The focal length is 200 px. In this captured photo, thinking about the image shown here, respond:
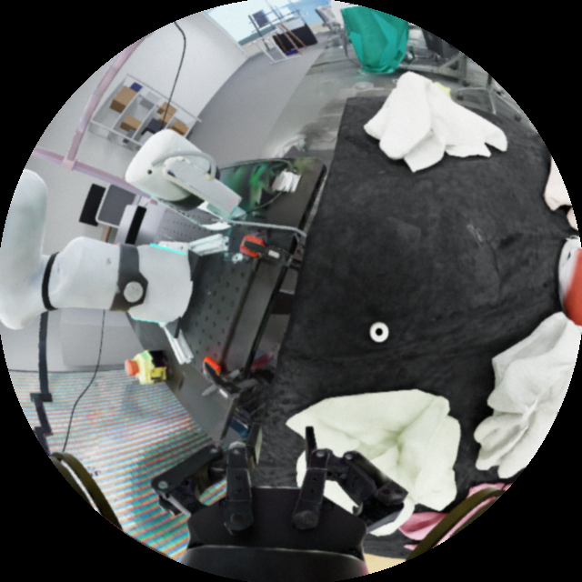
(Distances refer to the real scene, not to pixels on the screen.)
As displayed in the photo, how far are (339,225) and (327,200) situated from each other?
4.3cm

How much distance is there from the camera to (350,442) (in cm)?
16.6

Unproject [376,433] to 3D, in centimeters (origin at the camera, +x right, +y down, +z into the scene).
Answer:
(9.2, 15.3, 16.6)

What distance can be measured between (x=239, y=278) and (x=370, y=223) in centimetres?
21.6

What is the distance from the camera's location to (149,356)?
15.15 inches

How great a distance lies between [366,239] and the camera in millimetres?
219

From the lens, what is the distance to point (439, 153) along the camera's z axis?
16.7 centimetres

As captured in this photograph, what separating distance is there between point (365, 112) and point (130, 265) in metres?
0.457

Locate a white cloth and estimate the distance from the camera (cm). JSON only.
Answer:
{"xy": [506, 361], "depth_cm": 11.2}

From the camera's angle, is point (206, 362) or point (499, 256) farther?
point (206, 362)

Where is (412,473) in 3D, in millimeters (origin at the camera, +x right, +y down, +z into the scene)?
(108, 162, 104)

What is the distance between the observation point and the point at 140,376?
14.51 inches

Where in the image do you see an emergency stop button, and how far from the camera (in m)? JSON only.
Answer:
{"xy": [161, 360], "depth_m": 0.402}

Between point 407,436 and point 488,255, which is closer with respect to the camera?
point 407,436

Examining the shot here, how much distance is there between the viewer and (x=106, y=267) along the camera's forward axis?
8.10 inches

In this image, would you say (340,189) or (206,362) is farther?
(206,362)

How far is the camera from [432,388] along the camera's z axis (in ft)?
0.537

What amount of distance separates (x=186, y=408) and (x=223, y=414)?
0.464 feet

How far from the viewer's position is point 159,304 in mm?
298
